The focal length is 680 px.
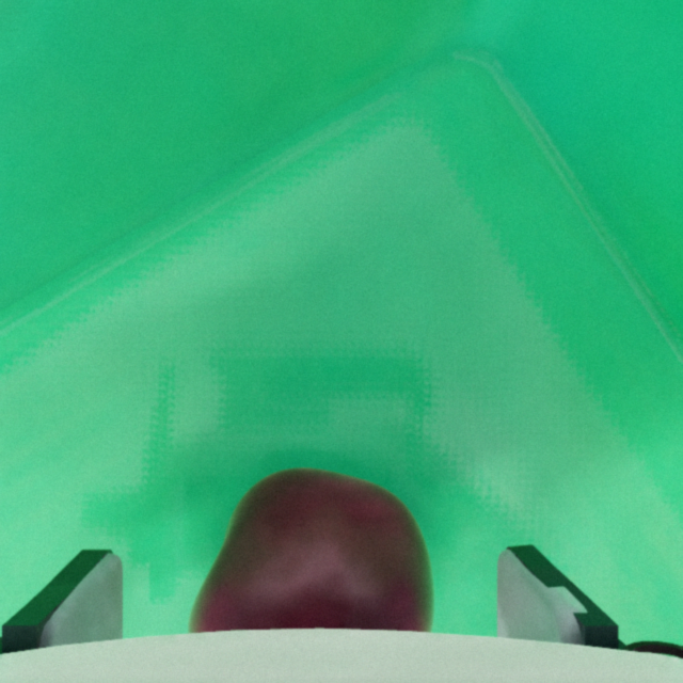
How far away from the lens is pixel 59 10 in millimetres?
101

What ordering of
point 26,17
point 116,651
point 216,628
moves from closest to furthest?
point 116,651, point 26,17, point 216,628

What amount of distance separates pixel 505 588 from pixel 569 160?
0.114 meters

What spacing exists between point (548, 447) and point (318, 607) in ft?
0.280

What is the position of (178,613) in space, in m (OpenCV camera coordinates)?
(-0.041, 0.069, 0.173)

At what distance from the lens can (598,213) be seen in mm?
187

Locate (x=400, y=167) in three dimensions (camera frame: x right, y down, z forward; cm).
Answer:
(1.6, -4.7, 18.4)

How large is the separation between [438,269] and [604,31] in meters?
0.067

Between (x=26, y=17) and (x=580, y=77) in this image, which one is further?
(x=580, y=77)

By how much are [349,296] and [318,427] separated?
36mm

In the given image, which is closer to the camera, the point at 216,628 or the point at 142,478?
the point at 216,628

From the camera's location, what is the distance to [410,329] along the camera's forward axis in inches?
7.17

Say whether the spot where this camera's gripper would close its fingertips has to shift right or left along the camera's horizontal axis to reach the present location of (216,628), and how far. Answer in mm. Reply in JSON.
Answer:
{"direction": "left", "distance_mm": 18}

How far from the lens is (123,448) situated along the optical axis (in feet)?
0.570

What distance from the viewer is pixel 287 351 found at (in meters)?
0.179

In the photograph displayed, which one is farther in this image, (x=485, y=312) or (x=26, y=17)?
(x=485, y=312)

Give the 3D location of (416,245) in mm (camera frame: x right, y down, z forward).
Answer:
(20, -26, 183)

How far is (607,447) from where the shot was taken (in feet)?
0.607

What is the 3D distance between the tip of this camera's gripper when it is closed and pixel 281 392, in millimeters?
54

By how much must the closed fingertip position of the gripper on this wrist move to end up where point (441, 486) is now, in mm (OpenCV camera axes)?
(32, -19, 32)

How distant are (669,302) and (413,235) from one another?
0.071 meters

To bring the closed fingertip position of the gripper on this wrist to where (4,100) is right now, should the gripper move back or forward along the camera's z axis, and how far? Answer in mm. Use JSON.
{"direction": "back", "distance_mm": 38}

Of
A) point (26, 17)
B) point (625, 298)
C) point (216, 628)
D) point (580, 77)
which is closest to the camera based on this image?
point (26, 17)

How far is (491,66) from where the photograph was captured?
0.187 meters

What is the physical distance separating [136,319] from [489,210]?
3.88 inches

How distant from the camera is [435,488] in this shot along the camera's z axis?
0.180 metres

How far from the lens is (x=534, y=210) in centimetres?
18.7
